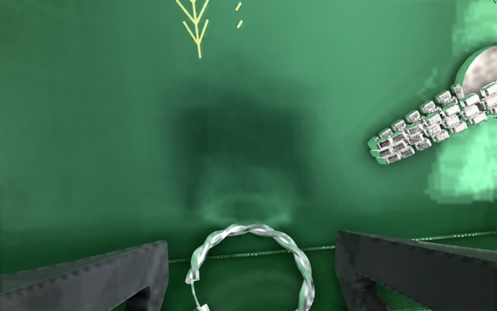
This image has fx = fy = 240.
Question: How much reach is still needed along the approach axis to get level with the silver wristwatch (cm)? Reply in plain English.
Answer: 1.0 centimetres more.

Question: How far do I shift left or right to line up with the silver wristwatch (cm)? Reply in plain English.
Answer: From here, 7.2 centimetres right.

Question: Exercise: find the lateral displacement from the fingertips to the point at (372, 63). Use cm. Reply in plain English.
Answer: Looks like 4.1 centimetres right.

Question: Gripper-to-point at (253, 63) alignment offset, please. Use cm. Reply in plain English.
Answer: Jog 0.1 centimetres right and 6.2 centimetres up.

